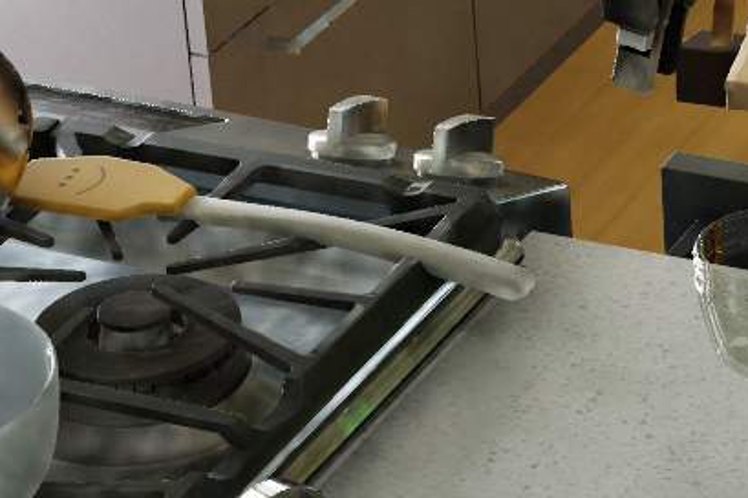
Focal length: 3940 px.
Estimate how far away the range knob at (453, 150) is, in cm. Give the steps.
Physical size: about 4.3 cm
Opposite edges: (418, 150), (491, 150)
Size in the image = 491 - 418 = 73 px
Distance from the camera = focal length * physical size / size in the image = 3940 * 4.3 / 73 = 232.1 cm
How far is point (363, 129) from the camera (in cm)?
226.5
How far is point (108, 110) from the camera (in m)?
2.393
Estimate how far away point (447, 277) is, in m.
2.083
